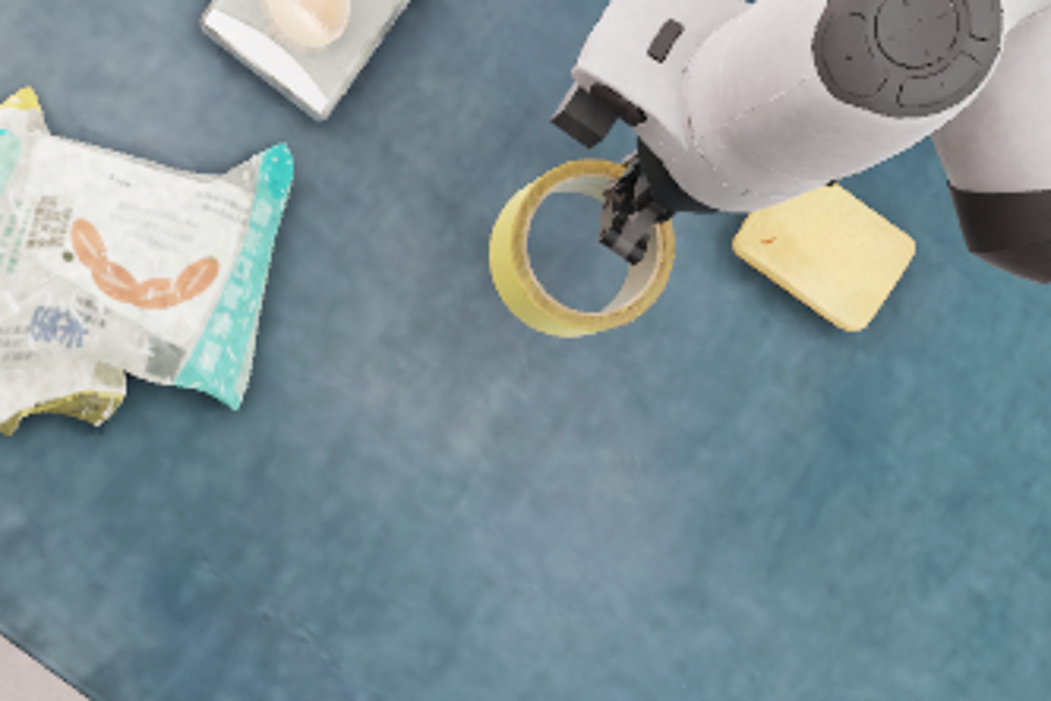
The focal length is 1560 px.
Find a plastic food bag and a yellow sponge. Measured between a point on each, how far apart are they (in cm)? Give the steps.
Plastic food bag: at (48, 389), depth ~ 102.2 cm
Yellow sponge: at (856, 244), depth ~ 106.6 cm
Gap in the image plane ~ 55.5 cm
Depth gap = 106.6 - 102.2 = 4.4 cm
Straight-line distance = sqrt(gap in the image plane**2 + depth gap**2) = sqrt(55.5**2 + 4.4**2) = 55.7 cm
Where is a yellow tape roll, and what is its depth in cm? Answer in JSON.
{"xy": [575, 178], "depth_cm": 93.3}
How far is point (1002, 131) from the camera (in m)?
0.66
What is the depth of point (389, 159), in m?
1.06
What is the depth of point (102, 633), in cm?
104.6
